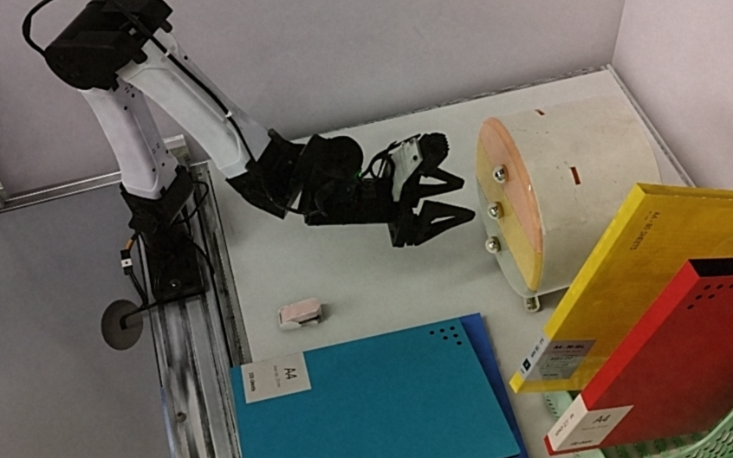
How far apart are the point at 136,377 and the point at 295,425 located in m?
0.27

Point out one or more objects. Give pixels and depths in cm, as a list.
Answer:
- red folder [660, 381]: 88.3 cm
- pink stapler [300, 312]: 118.9 cm
- teal blue folder [437, 394]: 104.8 cm

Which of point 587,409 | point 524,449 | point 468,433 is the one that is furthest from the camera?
point 524,449

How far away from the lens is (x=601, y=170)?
1.04 meters

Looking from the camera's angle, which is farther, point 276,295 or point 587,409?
point 276,295

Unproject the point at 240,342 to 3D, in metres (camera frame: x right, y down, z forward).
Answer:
(-0.175, 0.158, 1.207)

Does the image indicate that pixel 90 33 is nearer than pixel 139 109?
Yes

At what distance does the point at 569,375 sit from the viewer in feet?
3.27

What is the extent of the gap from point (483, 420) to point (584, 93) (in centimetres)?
68.3

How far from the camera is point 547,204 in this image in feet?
3.36

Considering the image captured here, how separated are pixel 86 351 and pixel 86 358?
0.041ft

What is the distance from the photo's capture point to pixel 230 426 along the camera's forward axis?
3.673 ft

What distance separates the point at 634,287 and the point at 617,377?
106mm

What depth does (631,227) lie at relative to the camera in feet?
2.70

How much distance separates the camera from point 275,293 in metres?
1.25

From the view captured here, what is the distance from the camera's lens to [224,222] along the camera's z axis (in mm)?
1335

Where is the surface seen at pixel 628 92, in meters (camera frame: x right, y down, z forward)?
(0.449, -0.234, 1.465)

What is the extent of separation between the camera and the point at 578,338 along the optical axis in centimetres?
94.3
